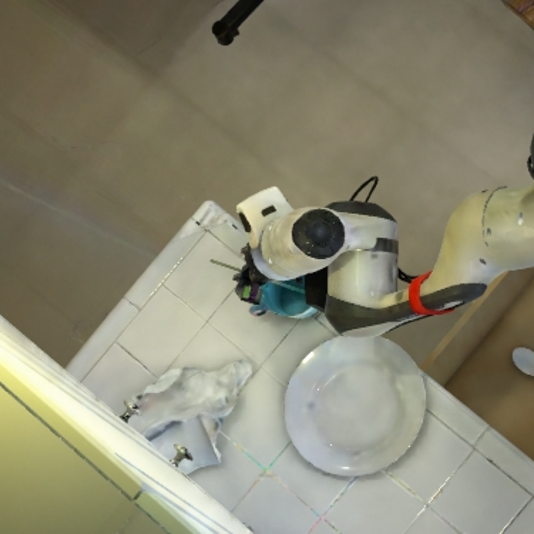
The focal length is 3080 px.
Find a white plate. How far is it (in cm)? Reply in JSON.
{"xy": [342, 379], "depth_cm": 448.5}
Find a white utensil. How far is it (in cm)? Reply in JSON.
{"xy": [526, 356], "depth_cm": 461.4}
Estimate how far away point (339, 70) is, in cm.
566.1
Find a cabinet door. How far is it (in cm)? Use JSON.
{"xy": [126, 467], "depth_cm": 306.8}
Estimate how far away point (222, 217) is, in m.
4.624
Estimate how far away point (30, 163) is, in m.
5.799
